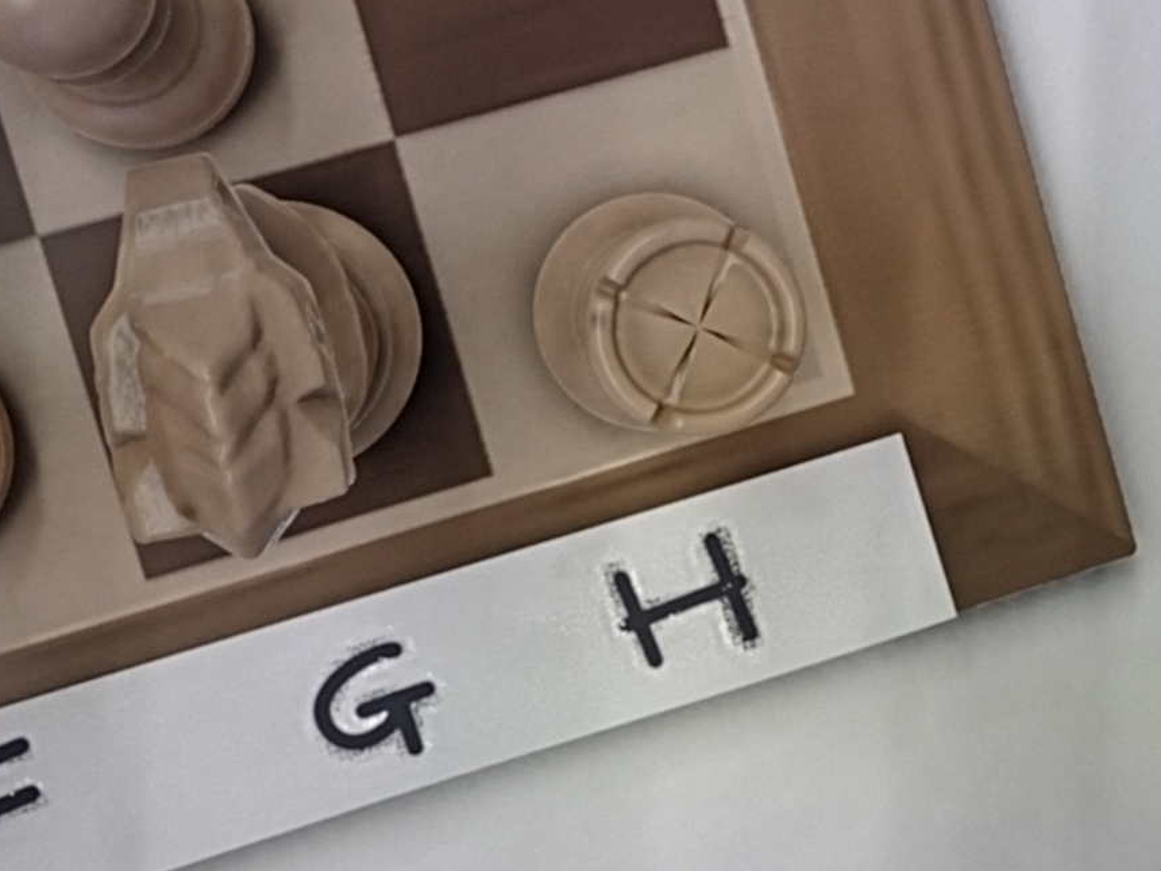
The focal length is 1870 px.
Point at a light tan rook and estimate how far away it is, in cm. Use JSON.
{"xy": [624, 316], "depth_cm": 16.3}
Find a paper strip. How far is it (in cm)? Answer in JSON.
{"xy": [724, 557], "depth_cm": 21.6}
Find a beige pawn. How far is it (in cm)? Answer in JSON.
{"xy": [99, 3], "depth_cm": 15.7}
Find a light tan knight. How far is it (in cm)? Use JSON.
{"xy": [238, 288], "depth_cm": 14.0}
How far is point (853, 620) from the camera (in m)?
0.219
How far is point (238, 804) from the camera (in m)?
0.207
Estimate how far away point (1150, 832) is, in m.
0.241
